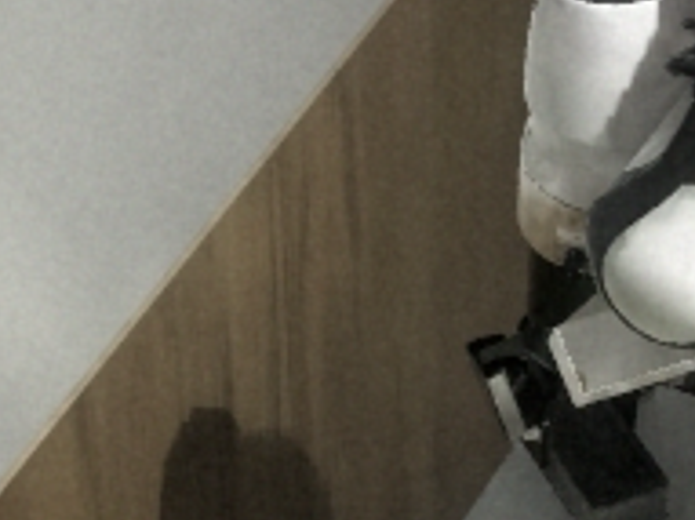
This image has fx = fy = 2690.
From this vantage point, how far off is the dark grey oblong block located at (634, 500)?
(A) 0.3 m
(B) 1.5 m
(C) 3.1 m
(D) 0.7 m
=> (B) 1.5 m
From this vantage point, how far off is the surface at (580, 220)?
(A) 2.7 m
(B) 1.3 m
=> (B) 1.3 m
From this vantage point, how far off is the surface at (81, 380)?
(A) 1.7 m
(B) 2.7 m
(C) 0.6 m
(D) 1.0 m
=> (A) 1.7 m
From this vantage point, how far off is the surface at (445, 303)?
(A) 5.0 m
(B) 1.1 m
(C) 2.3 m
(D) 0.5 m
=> (C) 2.3 m
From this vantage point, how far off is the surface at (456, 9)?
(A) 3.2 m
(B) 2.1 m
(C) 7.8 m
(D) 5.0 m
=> (B) 2.1 m
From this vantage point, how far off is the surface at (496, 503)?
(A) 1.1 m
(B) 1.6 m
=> (B) 1.6 m
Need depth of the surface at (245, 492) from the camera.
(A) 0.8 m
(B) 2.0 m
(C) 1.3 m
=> (B) 2.0 m
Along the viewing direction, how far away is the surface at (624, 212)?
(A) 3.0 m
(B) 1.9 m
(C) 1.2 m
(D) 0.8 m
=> (C) 1.2 m
